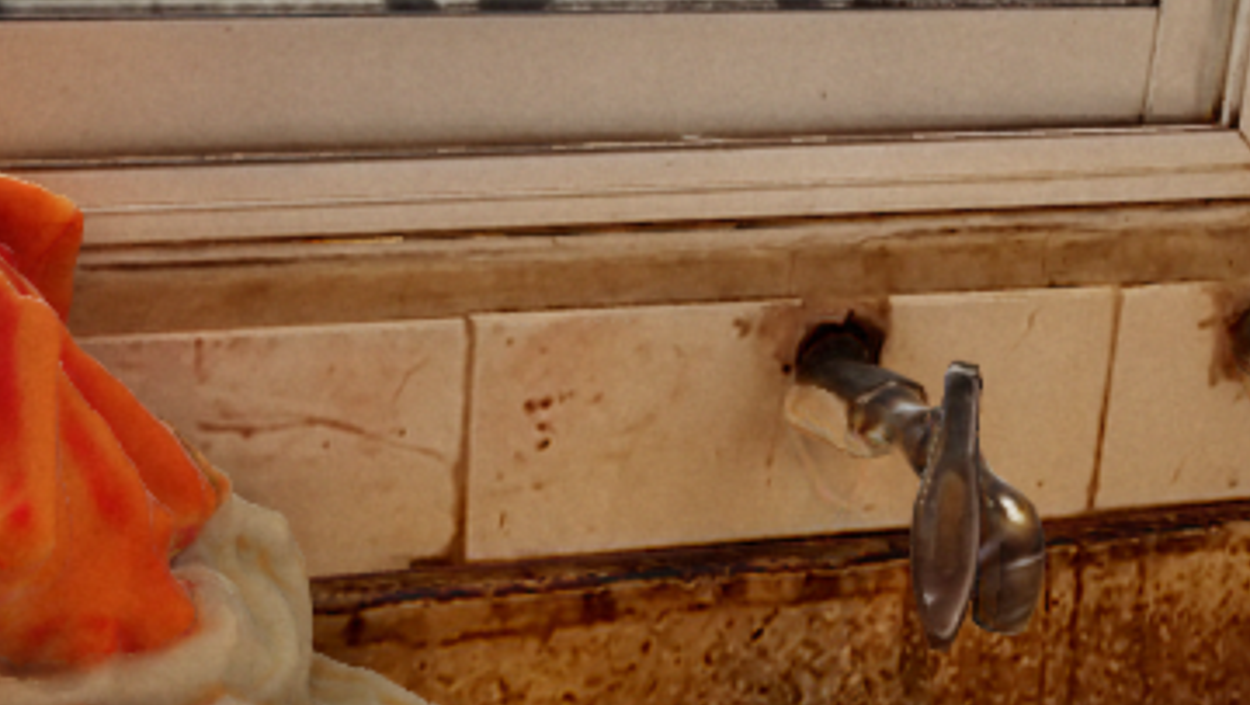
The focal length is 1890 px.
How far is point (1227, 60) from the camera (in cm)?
75.9
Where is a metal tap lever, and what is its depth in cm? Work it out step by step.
Location: (939, 550)
Endpoints: (946, 371), (946, 652)
Apparent size = 652 - 371 = 281 px
Real size ≈ 9.3 cm
Depth = focal length * real size / apparent size = 1890 * 9.3 / 281 = 62.6 cm
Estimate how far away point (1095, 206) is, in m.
0.748
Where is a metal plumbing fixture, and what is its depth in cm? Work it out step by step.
Location: (869, 411)
Endpoints: (848, 454), (877, 368)
Apparent size = sqrt((877 - 848)^2 + (454 - 368)^2) = 91 px
Real size ≈ 3.3 cm
Depth = focal length * real size / apparent size = 1890 * 3.3 / 91 = 68.5 cm
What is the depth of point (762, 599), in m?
0.722
